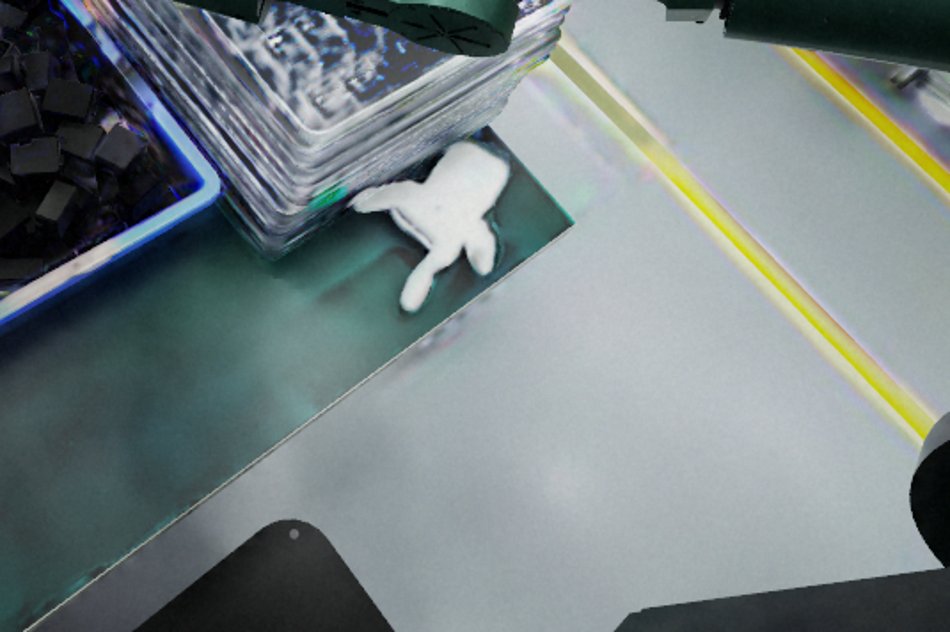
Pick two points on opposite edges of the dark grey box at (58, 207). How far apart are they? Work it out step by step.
Real size ≈ 5.0 cm
Opposite edges: (43, 234), (71, 186)
Apparent size = √((71 - 43)² + (234 - 186)²) = 56 px
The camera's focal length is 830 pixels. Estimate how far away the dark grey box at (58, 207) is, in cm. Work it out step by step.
Depth = focal length × real size / apparent size = 830 × 5.0 / 56 = 74.1 cm
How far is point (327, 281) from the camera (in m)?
0.859
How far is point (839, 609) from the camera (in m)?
0.257
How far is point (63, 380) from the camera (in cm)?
75.3
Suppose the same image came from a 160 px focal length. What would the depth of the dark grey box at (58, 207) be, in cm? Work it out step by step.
Depth = focal length × real size / apparent size = 160 × 5.0 / 56 = 14.3 cm
